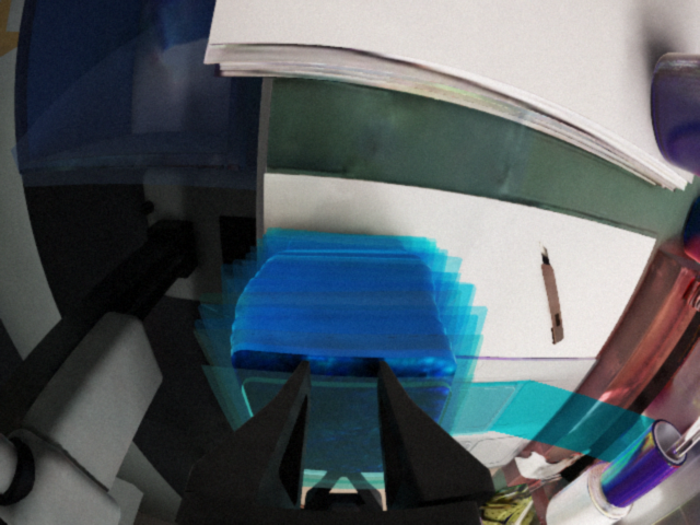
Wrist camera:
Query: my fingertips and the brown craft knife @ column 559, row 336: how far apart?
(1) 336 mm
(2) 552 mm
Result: (1)
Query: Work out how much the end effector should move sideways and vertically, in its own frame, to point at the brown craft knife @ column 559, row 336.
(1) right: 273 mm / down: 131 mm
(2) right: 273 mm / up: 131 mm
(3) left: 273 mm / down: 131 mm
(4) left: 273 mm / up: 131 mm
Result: (1)
